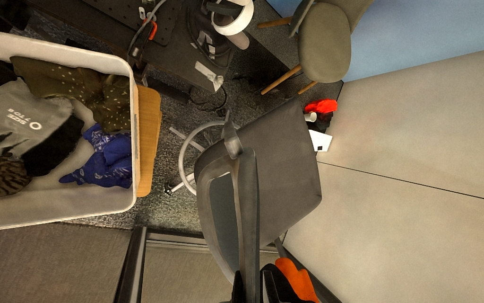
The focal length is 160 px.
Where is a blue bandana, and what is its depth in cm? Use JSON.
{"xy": [119, 172], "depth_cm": 39.5}
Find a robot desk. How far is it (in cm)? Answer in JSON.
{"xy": [165, 47], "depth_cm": 40.1}
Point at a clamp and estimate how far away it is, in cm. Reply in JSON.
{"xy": [134, 51], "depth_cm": 33.9}
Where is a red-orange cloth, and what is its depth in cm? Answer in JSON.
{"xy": [323, 104], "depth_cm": 151.0}
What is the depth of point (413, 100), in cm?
125.6
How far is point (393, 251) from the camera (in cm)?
106.2
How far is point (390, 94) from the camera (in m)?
1.402
